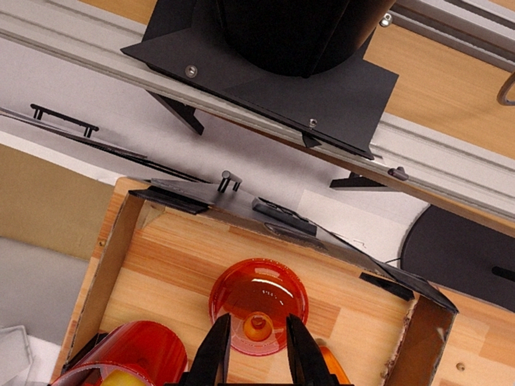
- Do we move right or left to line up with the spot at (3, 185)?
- Left for the spot at (3, 185).
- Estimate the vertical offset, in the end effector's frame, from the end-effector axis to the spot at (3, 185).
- It's 4.3 inches up in the gripper's frame.
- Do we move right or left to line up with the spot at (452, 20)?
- Right for the spot at (452, 20).
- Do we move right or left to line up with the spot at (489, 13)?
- Right for the spot at (489, 13).
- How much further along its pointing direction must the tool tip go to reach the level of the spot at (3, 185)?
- 4.4 inches or so.
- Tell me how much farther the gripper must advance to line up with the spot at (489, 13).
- The spot at (489, 13) is 0.4 inches ahead.
